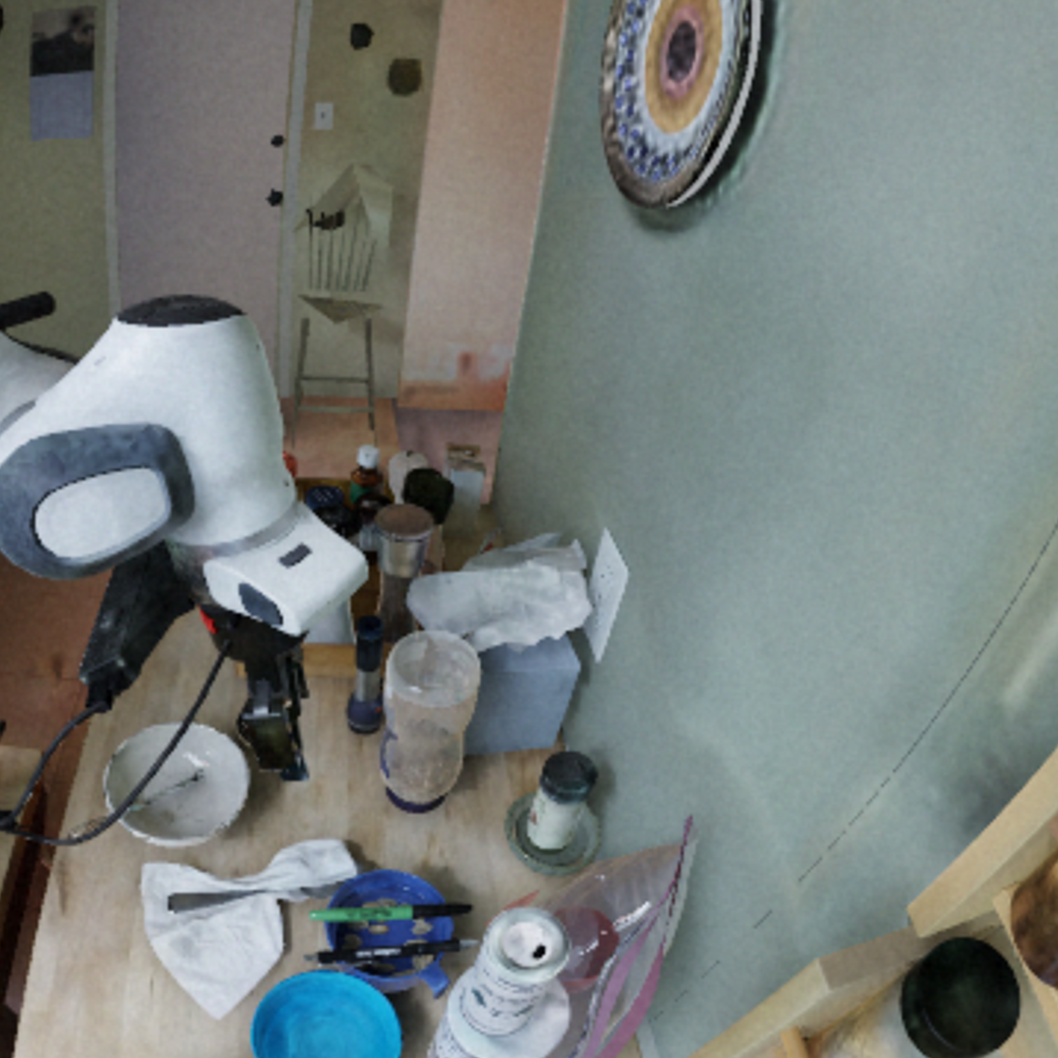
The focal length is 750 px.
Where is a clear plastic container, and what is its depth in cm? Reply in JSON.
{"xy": [422, 708], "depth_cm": 60.1}
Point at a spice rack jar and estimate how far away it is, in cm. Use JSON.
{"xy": [903, 1041], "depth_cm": 17.3}
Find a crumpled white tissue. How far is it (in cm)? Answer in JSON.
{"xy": [487, 599], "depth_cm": 68.9}
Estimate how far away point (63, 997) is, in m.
0.486
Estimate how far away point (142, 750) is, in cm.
69.0
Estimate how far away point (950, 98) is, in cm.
25.5
